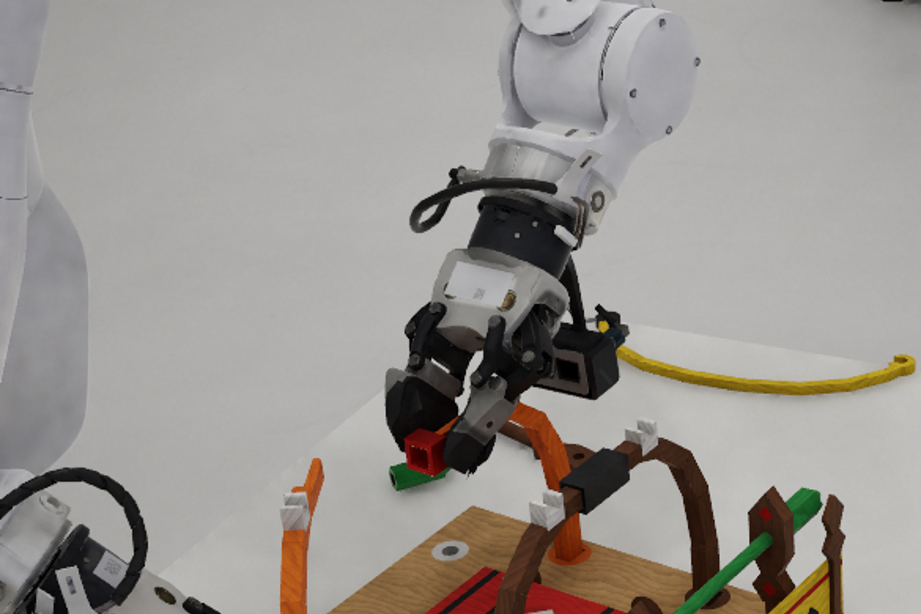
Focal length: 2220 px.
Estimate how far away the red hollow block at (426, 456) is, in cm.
125.5
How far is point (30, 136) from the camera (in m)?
1.42
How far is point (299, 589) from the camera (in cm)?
111.3
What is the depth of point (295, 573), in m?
1.12
